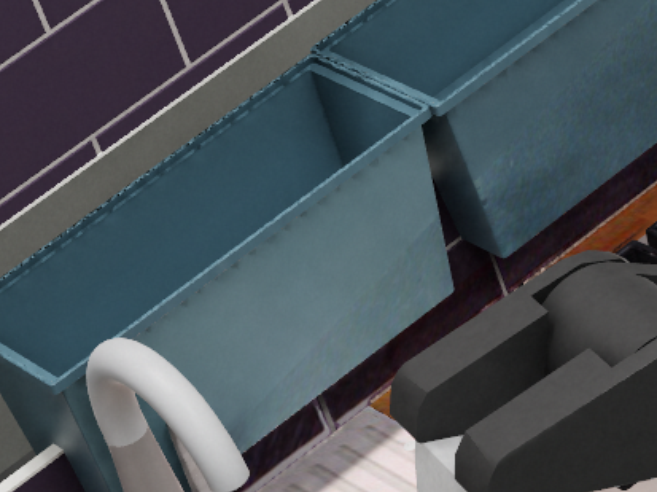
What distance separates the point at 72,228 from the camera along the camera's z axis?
2.098 meters

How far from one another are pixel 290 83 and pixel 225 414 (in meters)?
0.192

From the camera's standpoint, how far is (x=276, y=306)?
2.075 m

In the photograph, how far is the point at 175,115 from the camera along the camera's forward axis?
3.520 m

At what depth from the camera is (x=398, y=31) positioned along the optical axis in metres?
2.192

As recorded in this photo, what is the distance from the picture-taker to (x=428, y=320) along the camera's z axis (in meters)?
2.199

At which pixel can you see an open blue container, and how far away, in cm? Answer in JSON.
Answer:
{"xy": [525, 8], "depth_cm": 223.9}

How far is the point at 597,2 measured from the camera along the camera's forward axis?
2134mm

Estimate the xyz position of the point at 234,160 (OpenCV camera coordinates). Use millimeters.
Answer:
(-50, -46, 2145)

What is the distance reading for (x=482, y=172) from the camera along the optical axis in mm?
2129

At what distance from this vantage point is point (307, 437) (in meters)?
2.171

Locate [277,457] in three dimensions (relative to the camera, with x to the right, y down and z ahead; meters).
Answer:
(-0.027, 0.114, 2.163)
